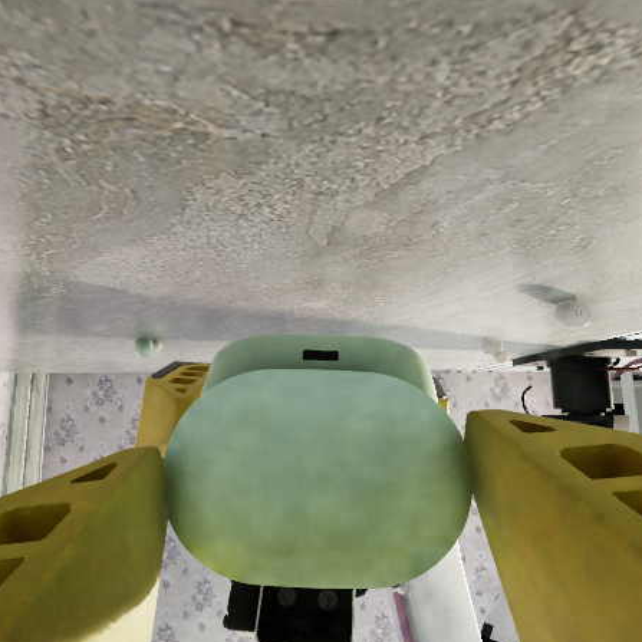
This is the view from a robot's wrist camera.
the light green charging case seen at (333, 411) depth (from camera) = 0.096 m
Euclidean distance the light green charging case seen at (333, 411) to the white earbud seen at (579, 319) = 0.249 m
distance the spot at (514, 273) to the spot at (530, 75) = 0.154 m
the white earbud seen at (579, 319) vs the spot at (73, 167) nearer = The spot at (73, 167)
